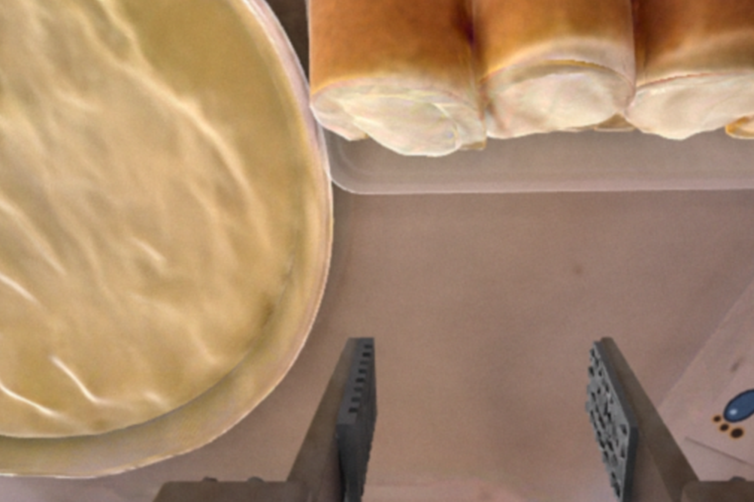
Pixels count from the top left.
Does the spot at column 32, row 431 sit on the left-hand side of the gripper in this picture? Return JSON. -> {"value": true}
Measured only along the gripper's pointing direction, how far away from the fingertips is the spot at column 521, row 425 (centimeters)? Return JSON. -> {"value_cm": 11.3}
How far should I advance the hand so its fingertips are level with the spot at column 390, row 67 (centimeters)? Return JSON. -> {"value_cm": 3.1}
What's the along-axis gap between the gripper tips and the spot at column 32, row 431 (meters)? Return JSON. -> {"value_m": 0.098}
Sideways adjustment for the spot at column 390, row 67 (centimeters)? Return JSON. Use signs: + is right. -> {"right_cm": -2.5}
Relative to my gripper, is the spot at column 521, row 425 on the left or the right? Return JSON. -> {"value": "right"}
